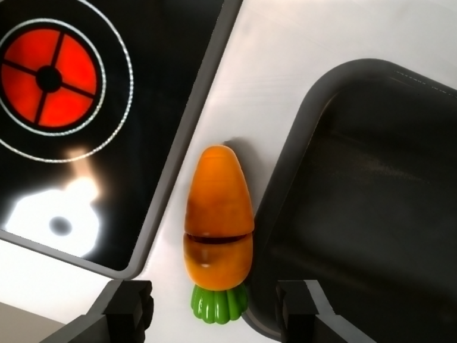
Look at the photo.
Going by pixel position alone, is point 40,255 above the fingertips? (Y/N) Y
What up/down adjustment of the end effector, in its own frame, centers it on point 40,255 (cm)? down 1.8 cm
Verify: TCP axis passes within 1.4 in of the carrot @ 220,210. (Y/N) Y
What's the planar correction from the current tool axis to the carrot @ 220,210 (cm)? right 0.2 cm, up 2.4 cm
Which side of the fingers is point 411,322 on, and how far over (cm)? right 16.0 cm
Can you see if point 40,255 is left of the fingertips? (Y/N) Y
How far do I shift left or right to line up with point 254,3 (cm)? right 2.0 cm
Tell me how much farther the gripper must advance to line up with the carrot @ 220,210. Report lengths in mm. about 22 mm
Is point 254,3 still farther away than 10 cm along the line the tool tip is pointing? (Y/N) N
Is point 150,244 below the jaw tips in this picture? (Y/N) N
